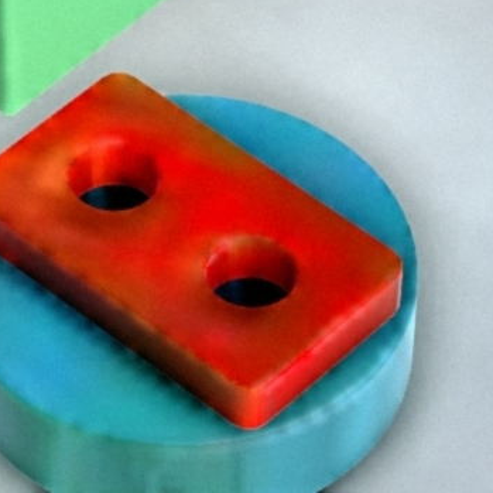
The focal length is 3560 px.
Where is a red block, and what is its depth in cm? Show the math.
Pixel: (218, 346)
Opposite edges: (29, 132), (342, 358)
Size in the image = √((342 − 29)² + (358 − 132)²) = 386 px
Real size ≈ 4.4 cm
Depth = focal length × real size ÷ size in the image = 3560 × 4.4 ÷ 386 = 40.6 cm
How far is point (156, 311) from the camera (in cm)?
37.7
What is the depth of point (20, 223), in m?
0.386
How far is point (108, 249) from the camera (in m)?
0.384
